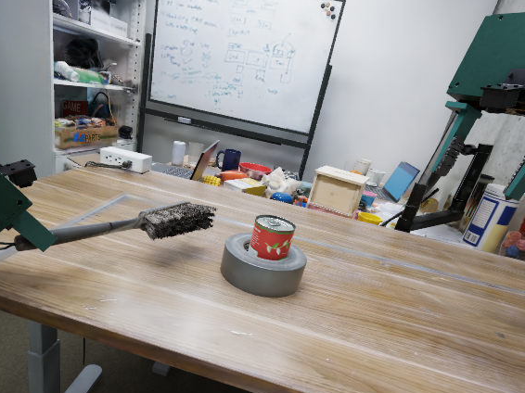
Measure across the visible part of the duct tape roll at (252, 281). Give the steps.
True span ≈ 13.3 cm
Edge pixels: (222, 255), (302, 277)
Apparent span = √((302 - 222)² + (277 - 255)²) = 83 px
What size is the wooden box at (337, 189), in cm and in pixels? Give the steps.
True span ≈ 15.5 cm
Edge pixels: (312, 183), (361, 196)
Apparent span = √((361 - 312)² + (196 - 183)²) = 51 px
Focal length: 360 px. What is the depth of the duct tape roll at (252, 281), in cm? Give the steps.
Distance from the camera = focal length × true span / apparent span = 360 × 13.3 / 83 = 57.7 cm
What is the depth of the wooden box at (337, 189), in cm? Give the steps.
Distance from the camera = focal length × true span / apparent span = 360 × 15.5 / 51 = 109.4 cm
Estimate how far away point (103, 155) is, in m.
1.070
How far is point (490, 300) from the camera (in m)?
0.700
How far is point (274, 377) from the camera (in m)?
0.404
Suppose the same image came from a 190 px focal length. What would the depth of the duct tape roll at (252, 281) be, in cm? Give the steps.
Distance from the camera = focal length × true span / apparent span = 190 × 13.3 / 83 = 30.4 cm
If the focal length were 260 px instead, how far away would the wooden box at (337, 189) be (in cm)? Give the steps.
Distance from the camera = focal length × true span / apparent span = 260 × 15.5 / 51 = 79.0 cm
